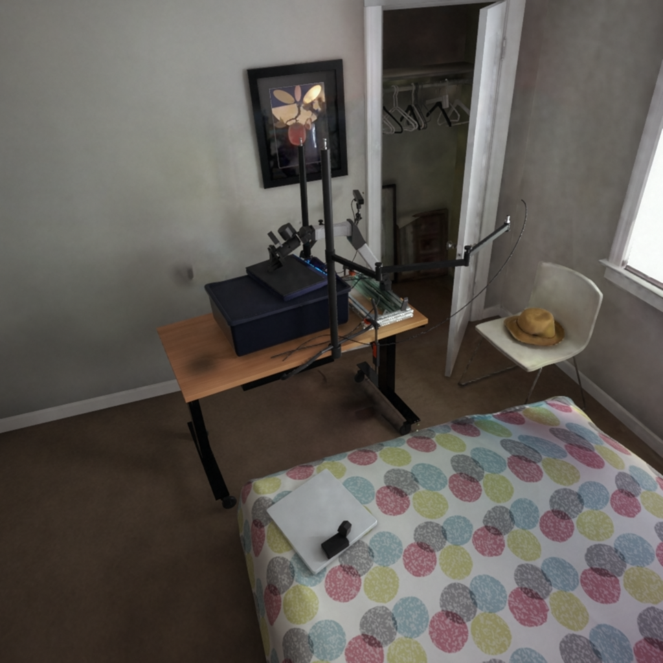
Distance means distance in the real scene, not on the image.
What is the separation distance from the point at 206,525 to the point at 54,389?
1.362 m

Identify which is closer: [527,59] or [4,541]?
[4,541]

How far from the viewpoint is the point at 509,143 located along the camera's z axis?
3.220 meters

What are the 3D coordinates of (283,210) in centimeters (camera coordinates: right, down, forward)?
(-27.9, -69.7, 299.2)

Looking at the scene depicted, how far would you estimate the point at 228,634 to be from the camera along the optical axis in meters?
2.105

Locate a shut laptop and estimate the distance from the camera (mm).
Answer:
(312, 518), 1962 mm

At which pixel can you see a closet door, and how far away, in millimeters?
(472, 173), 2658 millimeters

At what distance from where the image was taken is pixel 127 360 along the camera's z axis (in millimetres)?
3190

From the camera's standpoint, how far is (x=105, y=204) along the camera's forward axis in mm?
2677

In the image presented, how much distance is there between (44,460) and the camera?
116.18 inches

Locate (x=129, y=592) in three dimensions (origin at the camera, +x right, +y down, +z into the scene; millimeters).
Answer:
(-885, 1144, 2274)

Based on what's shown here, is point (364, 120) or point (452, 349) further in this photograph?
point (452, 349)

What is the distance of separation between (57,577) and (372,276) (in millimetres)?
1963

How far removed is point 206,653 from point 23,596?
898 millimetres

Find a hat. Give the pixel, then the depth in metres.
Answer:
(550,334), 2.830 metres

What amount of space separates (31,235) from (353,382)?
2005mm

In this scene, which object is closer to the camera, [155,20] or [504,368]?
[155,20]

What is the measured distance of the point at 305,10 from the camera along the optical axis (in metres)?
2.496

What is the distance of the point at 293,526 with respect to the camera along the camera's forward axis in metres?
1.938

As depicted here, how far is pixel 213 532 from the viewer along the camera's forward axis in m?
2.501

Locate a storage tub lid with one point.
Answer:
(238, 301)

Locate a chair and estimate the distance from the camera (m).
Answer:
(573, 295), 2.828 m
